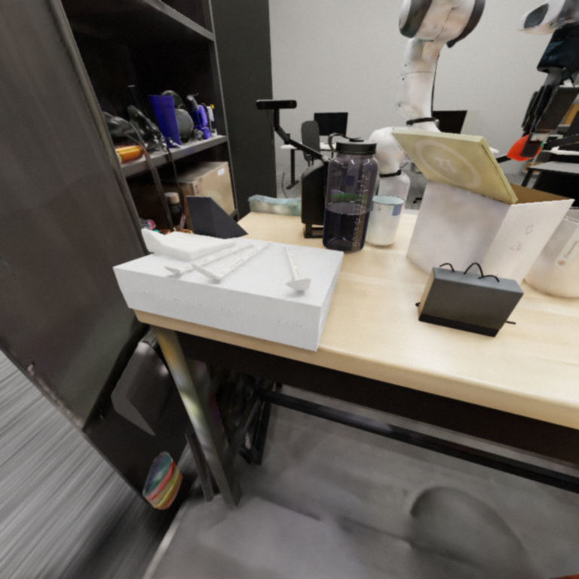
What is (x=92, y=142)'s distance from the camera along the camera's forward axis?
56.2 centimetres

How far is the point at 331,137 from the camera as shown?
0.438m

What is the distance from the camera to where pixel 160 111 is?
2.846 ft

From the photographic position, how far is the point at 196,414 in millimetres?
593

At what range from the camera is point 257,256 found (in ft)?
1.452

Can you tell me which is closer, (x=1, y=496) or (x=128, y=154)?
(x=128, y=154)

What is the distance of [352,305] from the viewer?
15.84 inches

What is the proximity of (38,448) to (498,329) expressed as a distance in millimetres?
1770

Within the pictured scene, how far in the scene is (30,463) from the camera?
1117 mm

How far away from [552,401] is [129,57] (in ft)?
6.060

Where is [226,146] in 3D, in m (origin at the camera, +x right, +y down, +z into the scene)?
(-0.337, -0.765, 1.377)

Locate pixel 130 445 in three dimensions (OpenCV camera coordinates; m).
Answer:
(-0.470, 0.461, 0.762)

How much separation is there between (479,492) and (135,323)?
140.3 centimetres

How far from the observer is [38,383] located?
496 millimetres

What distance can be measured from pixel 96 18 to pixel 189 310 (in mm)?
1116

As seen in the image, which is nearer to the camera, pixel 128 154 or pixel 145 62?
pixel 128 154
